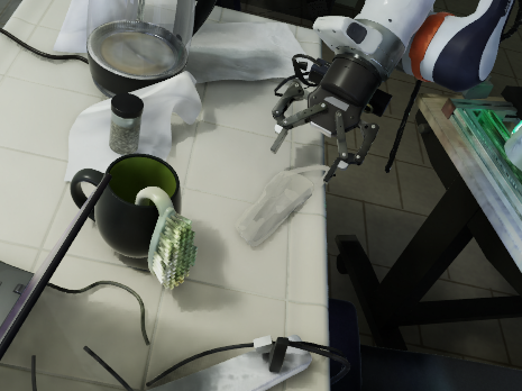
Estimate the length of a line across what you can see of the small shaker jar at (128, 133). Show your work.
True span ≈ 4.0 cm
Endpoints: (110, 132), (139, 134)
Span in pixels = √((139 - 110)² + (134 - 132)²) = 29 px
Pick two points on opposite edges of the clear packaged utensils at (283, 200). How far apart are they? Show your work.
True span ≈ 5.4 cm
Endpoints: (268, 184), (293, 210)
Span in pixels = √((293 - 268)² + (210 - 184)²) = 36 px
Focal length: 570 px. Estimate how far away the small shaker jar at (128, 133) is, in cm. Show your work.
Distance = focal length · true span / span in pixels = 570 · 4.0 / 29 = 78.6 cm
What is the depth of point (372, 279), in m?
1.835
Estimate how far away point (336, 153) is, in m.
2.416
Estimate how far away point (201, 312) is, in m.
0.682
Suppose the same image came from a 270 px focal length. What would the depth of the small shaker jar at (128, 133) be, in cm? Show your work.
Distance = focal length · true span / span in pixels = 270 · 4.0 / 29 = 37.2 cm
